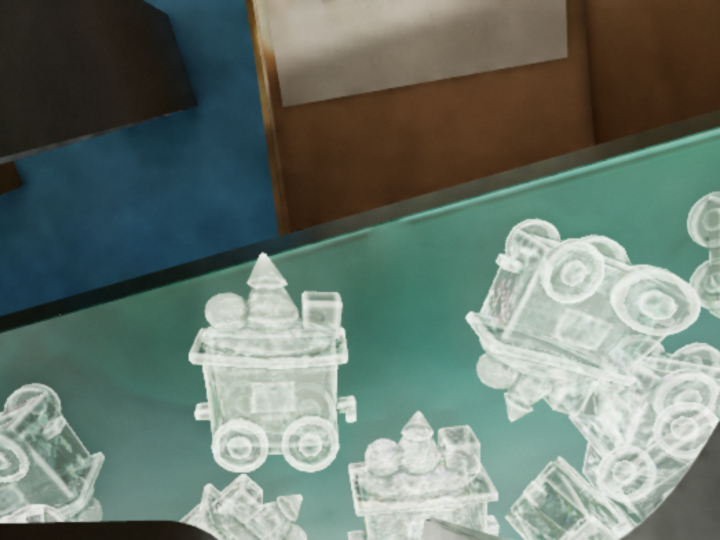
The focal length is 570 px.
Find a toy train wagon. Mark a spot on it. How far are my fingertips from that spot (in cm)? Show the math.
Where the fingertips would meet: at (284, 534), depth ~ 15.1 cm
Toy train wagon: at (296, 402), depth ~ 20.8 cm
Forward = object depth - fingertip depth = 20.8 - 15.1 = 5.7 cm
Right of the fingertips ~ 0.4 cm
Down from the fingertips ~ -2.2 cm
Total distance = sqrt(forward**2 + right**2 + down**2) = sqrt(5.7**2 + 0.4**2 + (-2.2)**2) = 6.1 cm
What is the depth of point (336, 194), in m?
0.727
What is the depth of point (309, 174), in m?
0.718
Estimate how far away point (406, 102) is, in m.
0.692
